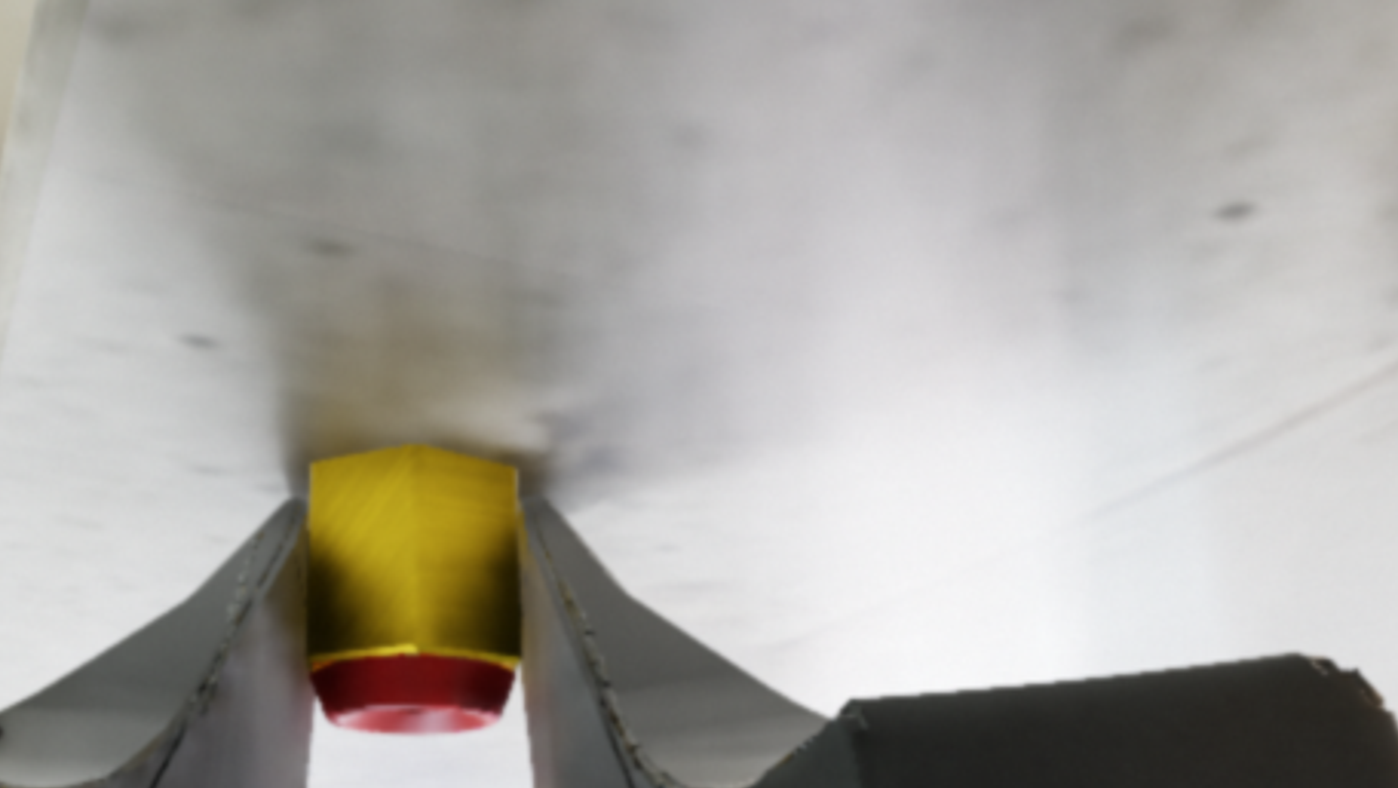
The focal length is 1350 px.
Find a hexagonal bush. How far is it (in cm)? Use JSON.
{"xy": [455, 565], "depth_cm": 13.2}
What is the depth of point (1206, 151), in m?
0.092
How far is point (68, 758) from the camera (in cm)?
7.1
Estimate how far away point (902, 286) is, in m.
0.109
